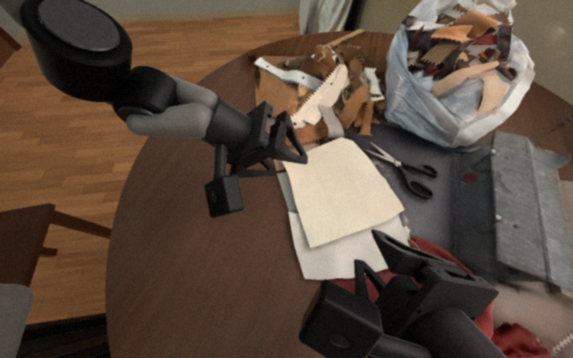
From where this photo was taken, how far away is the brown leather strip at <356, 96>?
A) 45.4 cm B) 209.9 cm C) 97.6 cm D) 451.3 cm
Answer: A)
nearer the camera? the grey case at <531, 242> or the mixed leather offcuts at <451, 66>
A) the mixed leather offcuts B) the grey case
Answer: B)
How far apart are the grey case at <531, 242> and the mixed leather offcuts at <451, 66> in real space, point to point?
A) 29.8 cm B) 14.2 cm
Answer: A)
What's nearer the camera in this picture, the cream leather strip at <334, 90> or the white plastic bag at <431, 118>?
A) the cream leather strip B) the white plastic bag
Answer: B)
